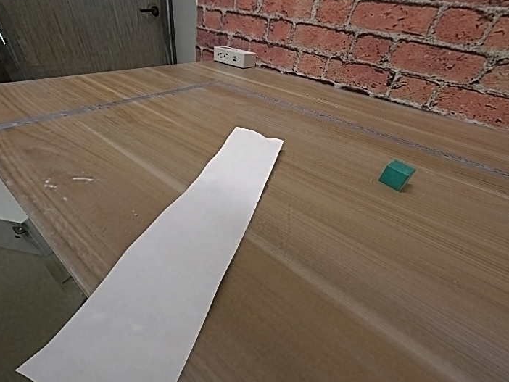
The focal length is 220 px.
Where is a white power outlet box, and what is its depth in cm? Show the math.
Location: (228, 54)
Edge pixels: (213, 53), (255, 62)
Size in the image = √((255 - 213)² + (62 - 53)²) = 43 px
Real size ≈ 15.4 cm
Depth = focal length × real size / size in the image = 220 × 15.4 / 43 = 78.8 cm
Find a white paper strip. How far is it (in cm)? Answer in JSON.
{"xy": [105, 358], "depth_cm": 12.4}
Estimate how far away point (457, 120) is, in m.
0.54
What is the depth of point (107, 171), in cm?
25.4
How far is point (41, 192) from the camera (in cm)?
21.9
